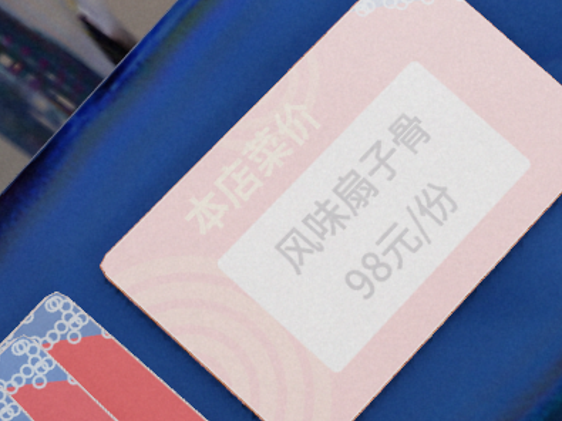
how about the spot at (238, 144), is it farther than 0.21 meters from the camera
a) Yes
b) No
a
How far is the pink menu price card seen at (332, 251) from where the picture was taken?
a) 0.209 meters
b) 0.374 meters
b
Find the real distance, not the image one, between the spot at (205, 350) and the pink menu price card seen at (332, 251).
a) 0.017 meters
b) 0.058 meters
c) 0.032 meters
c
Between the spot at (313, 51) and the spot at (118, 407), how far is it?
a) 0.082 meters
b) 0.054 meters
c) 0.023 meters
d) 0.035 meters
a
